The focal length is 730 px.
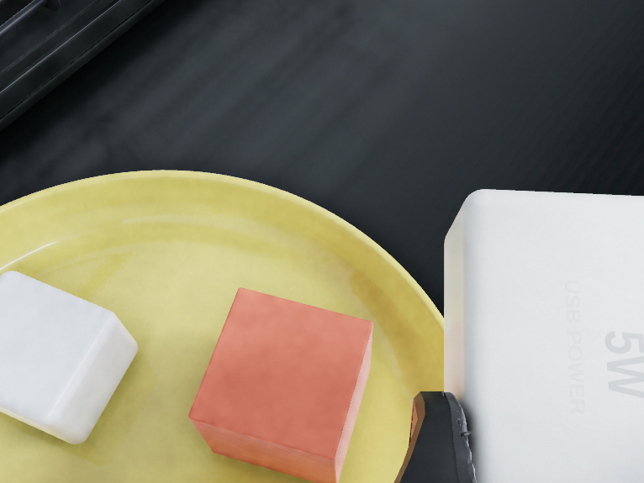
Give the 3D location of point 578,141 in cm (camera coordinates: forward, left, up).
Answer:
(25.6, -9.1, 3.6)

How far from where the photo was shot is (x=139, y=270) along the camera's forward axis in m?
0.23

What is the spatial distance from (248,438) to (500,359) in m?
0.08

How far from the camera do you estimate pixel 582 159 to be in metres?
0.25

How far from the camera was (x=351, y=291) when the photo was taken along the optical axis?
22.1 cm

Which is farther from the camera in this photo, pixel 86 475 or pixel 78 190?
pixel 78 190

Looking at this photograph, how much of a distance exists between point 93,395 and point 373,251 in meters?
0.09

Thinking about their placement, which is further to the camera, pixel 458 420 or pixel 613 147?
pixel 613 147

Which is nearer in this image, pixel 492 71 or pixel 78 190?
pixel 78 190

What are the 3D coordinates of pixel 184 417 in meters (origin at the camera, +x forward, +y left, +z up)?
(0.206, 0.038, -0.049)

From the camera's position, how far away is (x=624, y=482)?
10.2cm

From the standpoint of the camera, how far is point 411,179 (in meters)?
0.25

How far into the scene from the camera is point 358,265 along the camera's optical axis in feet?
0.72

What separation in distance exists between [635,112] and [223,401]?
18.5 cm

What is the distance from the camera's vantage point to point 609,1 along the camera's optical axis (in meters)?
0.29

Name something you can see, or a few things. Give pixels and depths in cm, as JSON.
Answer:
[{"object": "white power adapter", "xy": [615, 365], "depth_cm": 10.6}, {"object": "white cube", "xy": [52, 380], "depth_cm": 18.3}, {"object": "red-orange cube", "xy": [249, 398], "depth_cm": 17.2}]

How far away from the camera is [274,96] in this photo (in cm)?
26.6
